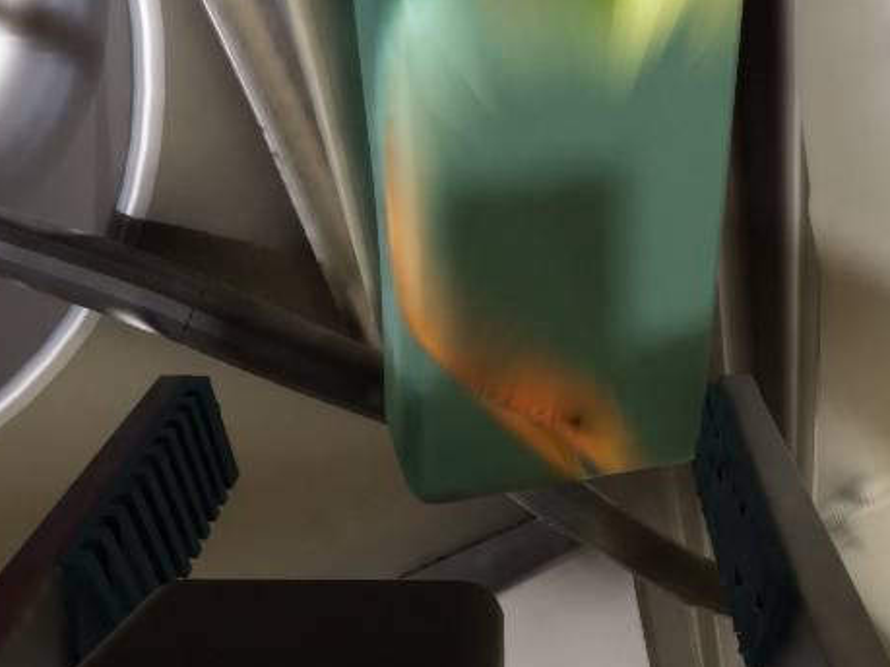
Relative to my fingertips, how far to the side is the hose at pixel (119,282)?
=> left 8.1 centimeters
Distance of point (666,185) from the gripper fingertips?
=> about 5.8 centimeters
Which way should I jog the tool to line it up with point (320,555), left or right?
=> left
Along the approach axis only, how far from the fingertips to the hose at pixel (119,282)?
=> about 4.0 centimeters
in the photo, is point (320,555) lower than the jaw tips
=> yes
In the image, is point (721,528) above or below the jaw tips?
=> below
